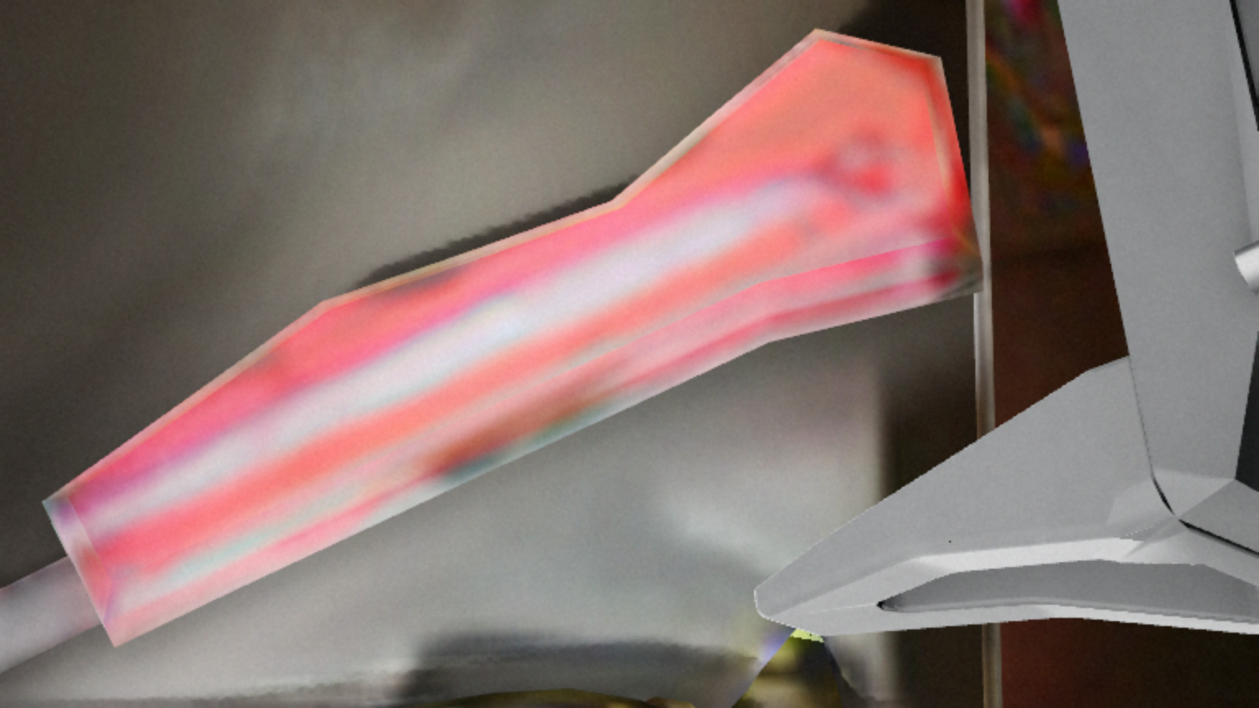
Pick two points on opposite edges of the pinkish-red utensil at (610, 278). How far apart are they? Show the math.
Real size ≈ 15.9 cm
Edges: (46, 510), (957, 136)
Size in the image = √((957 - 46)² + (510 - 136)²) = 985 px
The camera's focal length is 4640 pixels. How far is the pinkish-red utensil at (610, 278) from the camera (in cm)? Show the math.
Depth = focal length · real size / size in the image = 4640 · 15.9 / 985 = 74.9 cm
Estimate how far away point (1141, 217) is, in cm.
52.5
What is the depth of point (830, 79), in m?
0.758
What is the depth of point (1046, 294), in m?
1.172
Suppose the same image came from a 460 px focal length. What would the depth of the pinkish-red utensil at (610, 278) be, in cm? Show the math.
Depth = focal length · real size / size in the image = 460 · 15.9 / 985 = 7.4 cm
